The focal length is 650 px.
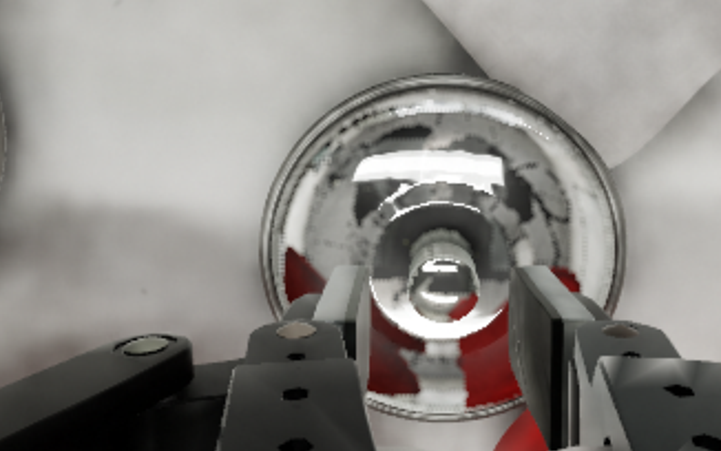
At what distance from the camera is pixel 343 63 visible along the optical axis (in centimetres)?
16.3

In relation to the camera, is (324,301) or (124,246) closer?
(324,301)

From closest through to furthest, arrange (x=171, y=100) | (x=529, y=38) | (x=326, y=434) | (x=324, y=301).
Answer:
(x=326, y=434), (x=324, y=301), (x=529, y=38), (x=171, y=100)

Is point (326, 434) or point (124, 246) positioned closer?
point (326, 434)

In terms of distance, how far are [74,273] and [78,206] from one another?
18 mm

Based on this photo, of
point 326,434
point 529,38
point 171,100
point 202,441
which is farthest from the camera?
point 171,100

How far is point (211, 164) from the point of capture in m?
0.171

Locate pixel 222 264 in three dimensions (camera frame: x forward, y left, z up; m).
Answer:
(0.178, 0.037, -0.010)

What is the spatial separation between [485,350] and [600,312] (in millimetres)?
57

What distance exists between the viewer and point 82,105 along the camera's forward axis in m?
0.170

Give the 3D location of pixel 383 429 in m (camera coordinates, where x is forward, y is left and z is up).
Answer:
(0.186, -0.007, -0.057)

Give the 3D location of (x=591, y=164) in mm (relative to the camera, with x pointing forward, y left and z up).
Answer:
(157, -57, 15)

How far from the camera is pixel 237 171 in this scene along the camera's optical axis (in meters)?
0.171

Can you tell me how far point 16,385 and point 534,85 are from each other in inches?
4.79

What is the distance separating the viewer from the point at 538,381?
0.104m

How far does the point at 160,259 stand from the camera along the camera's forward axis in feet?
0.585

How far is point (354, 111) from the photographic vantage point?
159 mm

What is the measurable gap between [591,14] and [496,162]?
0.132ft

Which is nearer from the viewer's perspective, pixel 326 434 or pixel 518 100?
pixel 326 434

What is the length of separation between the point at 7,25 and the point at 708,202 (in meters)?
0.184

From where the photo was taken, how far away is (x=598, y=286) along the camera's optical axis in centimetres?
16.1

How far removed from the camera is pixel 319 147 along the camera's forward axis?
160mm
